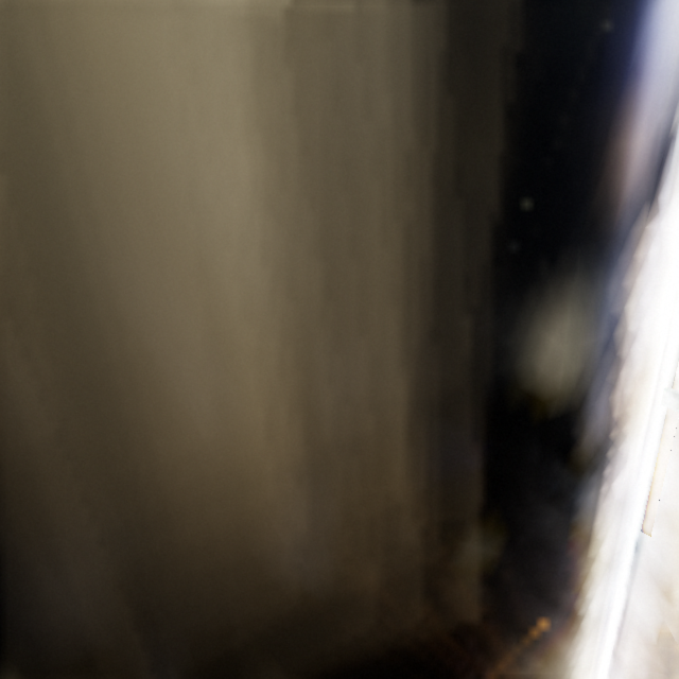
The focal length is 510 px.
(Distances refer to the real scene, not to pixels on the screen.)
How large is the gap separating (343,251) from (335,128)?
81 millimetres

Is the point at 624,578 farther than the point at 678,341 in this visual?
Yes

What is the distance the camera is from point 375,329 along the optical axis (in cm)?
39.5

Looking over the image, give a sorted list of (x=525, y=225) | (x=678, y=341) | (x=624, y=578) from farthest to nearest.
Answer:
(x=624, y=578) > (x=678, y=341) > (x=525, y=225)

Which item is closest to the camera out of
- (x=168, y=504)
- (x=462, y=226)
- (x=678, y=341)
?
(x=168, y=504)

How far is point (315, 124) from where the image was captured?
322 millimetres

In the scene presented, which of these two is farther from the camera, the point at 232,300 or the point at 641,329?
the point at 641,329

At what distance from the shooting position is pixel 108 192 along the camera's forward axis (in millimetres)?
282

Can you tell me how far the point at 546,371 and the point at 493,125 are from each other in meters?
0.247

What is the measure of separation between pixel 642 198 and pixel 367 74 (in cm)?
31.7

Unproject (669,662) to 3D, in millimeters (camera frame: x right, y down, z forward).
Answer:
(459, 449, 708)

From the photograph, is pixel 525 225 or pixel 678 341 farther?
pixel 678 341

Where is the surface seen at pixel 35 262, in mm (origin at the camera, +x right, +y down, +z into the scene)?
(-165, -42, 277)

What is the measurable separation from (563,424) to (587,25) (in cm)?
37.3

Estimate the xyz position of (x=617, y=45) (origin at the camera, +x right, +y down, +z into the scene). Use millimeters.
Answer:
(225, -238, 412)

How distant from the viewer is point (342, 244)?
14.10 inches

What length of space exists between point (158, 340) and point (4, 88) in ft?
0.495

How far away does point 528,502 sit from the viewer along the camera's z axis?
0.568m

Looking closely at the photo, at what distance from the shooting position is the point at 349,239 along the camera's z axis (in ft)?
1.179

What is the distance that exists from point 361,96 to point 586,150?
222 mm

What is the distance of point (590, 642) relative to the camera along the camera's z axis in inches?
30.14

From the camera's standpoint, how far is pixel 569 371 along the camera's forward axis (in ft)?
1.718

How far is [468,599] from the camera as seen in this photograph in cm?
57.8
